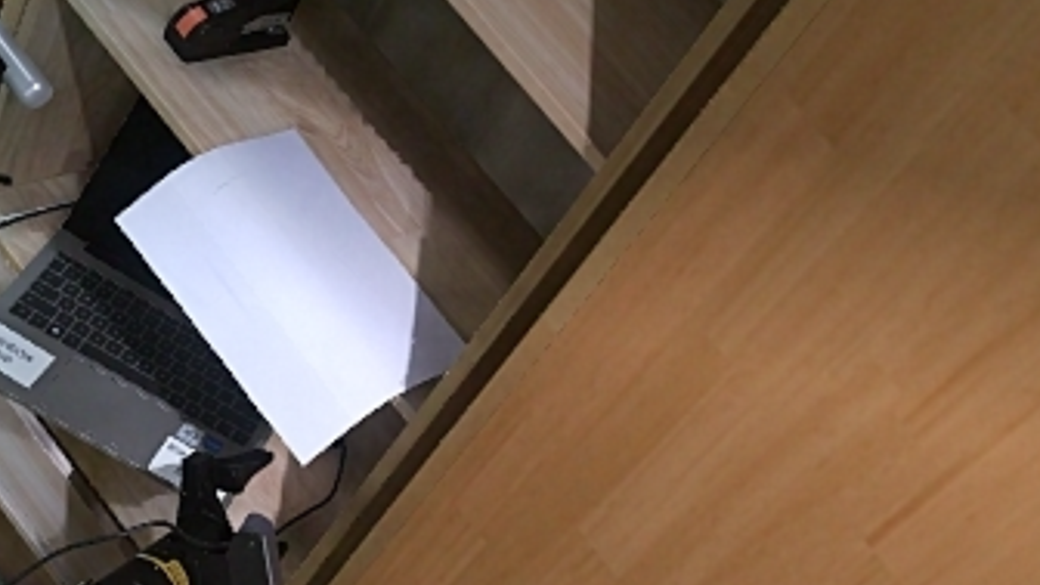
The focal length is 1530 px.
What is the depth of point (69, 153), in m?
1.744
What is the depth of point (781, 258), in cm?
97.0
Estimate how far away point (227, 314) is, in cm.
138.4
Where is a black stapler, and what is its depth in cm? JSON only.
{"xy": [264, 4], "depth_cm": 149.8}
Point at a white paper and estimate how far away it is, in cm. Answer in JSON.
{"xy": [249, 236], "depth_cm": 139.7}
